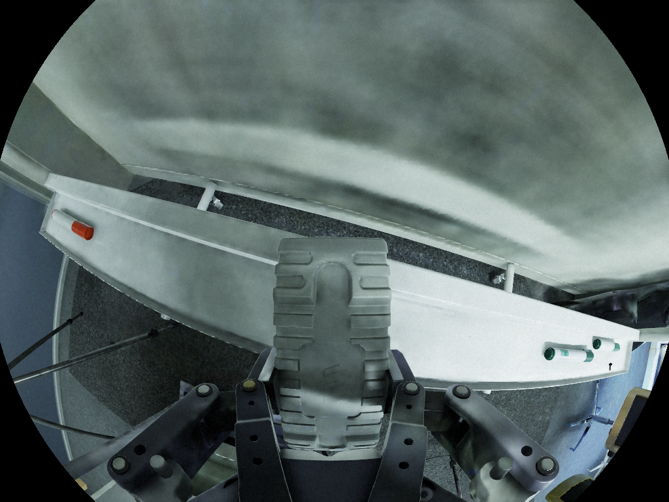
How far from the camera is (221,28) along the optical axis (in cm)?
21.4

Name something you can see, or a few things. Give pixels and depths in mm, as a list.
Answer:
- marker (564,356): 181 mm
- eraser (321,358): 98 mm

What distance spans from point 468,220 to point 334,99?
51.3 cm

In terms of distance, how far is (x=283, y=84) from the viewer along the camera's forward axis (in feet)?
1.086

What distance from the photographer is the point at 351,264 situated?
0.354 ft

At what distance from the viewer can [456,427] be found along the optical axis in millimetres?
73

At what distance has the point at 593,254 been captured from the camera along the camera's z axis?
0.482m

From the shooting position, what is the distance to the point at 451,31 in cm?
17.2

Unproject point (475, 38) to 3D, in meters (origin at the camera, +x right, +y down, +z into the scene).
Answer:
(0.167, -0.252, 0.167)

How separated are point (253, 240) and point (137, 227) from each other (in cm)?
15.6

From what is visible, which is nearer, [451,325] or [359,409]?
[359,409]

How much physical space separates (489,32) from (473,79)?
0.080 m

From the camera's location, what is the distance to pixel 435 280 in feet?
0.593

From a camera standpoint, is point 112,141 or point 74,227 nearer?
point 74,227

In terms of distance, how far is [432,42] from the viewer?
0.197 m

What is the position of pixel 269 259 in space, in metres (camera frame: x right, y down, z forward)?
(-0.050, 0.007, 0.178)

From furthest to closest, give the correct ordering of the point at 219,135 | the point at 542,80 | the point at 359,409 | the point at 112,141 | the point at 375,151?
the point at 112,141 > the point at 219,135 > the point at 375,151 > the point at 542,80 > the point at 359,409

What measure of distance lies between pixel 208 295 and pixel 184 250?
0.052 meters
